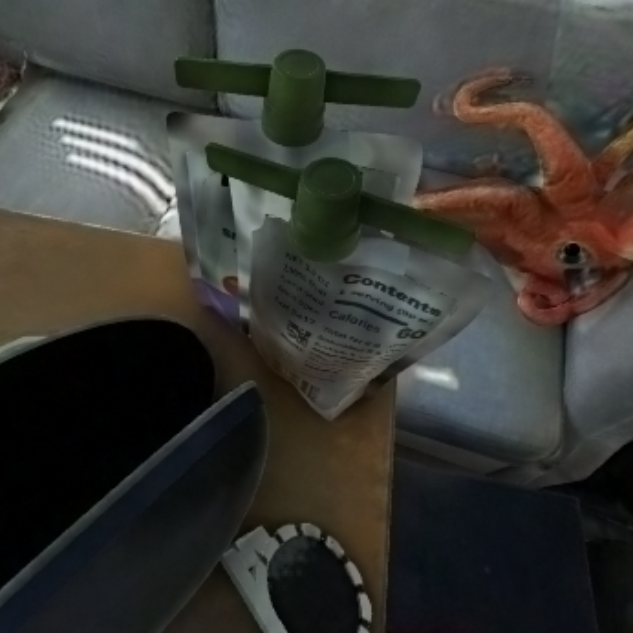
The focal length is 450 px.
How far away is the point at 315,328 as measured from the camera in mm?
149

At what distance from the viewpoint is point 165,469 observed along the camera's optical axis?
11.6 centimetres

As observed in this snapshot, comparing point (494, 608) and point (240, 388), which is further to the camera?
point (494, 608)

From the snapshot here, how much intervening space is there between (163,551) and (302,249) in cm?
8.2

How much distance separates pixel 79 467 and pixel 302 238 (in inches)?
5.56

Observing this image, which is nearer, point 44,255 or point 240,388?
point 240,388

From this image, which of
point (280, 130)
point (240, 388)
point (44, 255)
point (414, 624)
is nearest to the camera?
point (280, 130)

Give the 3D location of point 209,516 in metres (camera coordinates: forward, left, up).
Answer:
(0.124, 0.031, -0.053)

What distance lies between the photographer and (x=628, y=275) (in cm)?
82.4

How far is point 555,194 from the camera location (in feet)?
2.418

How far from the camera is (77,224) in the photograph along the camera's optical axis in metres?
0.230

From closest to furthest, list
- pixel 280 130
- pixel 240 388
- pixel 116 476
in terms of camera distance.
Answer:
1. pixel 280 130
2. pixel 240 388
3. pixel 116 476

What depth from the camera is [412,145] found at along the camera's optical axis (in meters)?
0.130

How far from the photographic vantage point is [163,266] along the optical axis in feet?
0.739

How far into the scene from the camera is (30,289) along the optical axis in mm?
209

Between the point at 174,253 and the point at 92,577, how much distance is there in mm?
162

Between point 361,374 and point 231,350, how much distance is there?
0.067 m

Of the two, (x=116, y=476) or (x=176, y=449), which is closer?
(x=176, y=449)

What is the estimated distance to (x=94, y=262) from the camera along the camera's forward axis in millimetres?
221

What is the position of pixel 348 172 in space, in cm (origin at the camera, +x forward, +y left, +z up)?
(9.6, -0.6, 3.3)

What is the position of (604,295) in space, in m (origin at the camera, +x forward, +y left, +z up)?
(0.823, -0.480, 0.049)

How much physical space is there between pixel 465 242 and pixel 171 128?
9.4cm

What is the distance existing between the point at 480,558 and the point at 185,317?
2.132 ft
